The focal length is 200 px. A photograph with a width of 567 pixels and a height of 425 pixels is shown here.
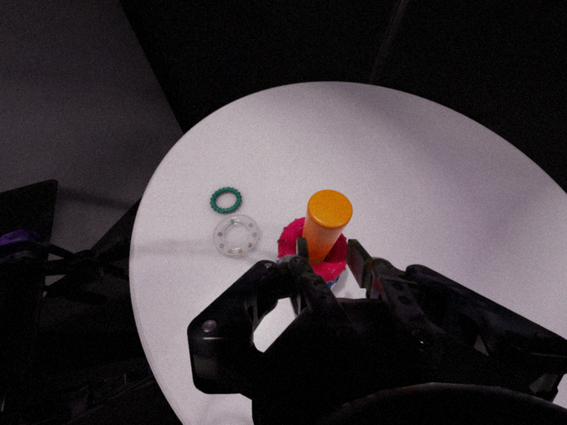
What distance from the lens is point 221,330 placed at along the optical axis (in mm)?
71

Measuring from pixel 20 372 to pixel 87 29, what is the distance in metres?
1.604

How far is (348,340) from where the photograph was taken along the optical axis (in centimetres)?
6.3

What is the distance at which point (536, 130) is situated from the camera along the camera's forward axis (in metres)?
0.927

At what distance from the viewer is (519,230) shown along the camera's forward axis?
1.258 feet

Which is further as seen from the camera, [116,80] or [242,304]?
[116,80]

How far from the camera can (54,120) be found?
106.5cm

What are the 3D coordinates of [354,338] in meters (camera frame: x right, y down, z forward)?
(0.023, 0.041, 0.064)

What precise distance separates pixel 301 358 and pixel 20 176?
5.504ft

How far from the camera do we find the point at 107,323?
4.017 feet

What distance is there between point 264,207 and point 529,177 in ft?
1.983

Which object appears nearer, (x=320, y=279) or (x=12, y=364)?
(x=320, y=279)

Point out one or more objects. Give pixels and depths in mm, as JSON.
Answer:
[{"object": "clear ring", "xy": [219, 240], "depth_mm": 340}, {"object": "orange stand", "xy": [334, 205], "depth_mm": 177}, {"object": "green ring", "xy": [230, 190], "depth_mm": 411}]

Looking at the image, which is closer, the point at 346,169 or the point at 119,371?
the point at 346,169

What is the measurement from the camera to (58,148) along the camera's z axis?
1118 mm

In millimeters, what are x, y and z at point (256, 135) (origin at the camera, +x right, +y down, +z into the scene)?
(-71, -200, 515)

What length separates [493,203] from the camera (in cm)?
41.4

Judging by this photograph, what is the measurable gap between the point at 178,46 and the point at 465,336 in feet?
6.063
